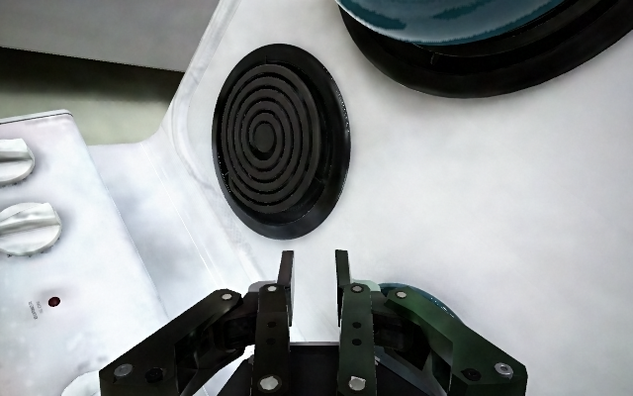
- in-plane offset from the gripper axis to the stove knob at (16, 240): 0.243 m left, 0.035 m down
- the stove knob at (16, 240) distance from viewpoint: 0.332 m
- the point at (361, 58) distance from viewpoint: 0.335 m
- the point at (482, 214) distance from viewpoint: 0.287 m
